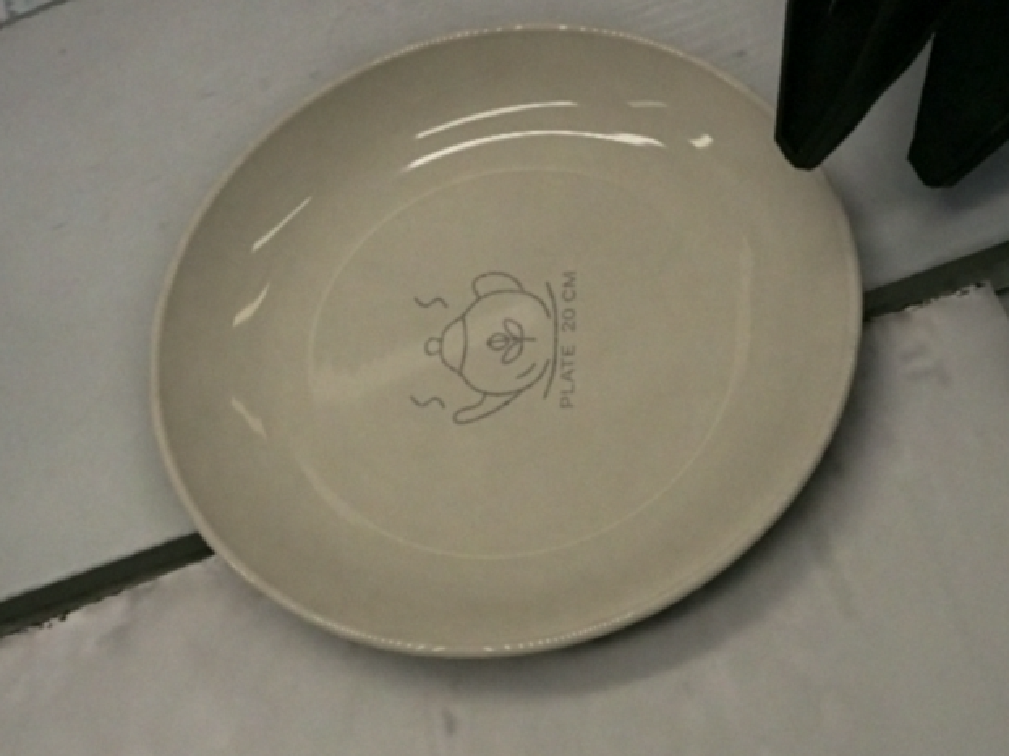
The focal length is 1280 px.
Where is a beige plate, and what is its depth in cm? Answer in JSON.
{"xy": [601, 428], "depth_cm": 35.6}
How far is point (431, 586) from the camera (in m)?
0.342
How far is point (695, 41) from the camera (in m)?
0.411
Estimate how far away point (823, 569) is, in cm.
33.7
